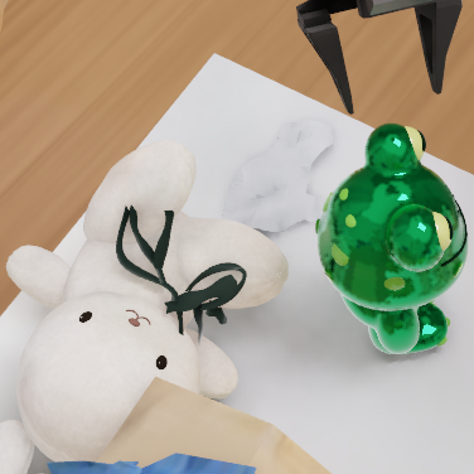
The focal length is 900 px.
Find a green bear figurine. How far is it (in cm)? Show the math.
Position in the image: (387, 226)
Opposite edges: (327, 278), (461, 210)
Size in the image = √((461 − 327)² + (278 − 210)²) = 150 px
Actual size ≈ 11.6 cm
Depth = focal length × actual size ÷ size in the image = 900 × 11.6 ÷ 150 = 69.6 cm
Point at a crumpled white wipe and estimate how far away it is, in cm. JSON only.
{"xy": [276, 199], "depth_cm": 94.4}
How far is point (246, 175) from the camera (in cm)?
96.8
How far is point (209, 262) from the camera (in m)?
0.802
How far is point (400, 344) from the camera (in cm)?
76.3
